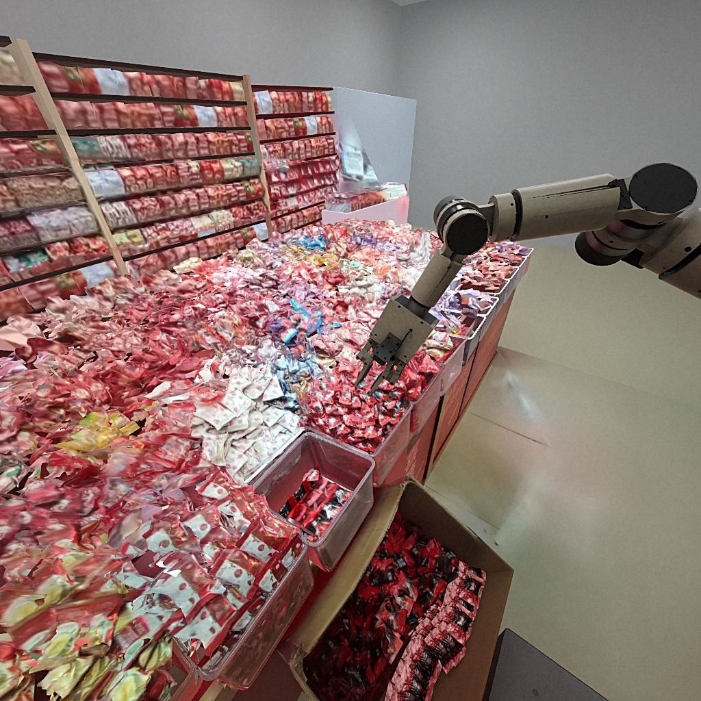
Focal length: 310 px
please estimate depth for point x=298, y=407
Use cm.
76.7 cm
what is distance between point x=298, y=407 and the clear display bin at x=246, y=655
Use cm.
44.2 cm
point x=457, y=700 vs the clear display bin at x=246, y=655, which is further away
point x=457, y=700
What is the Euclidean distance between the brown cardboard box at x=415, y=504 and point x=575, y=210? Use cm.
70.3 cm
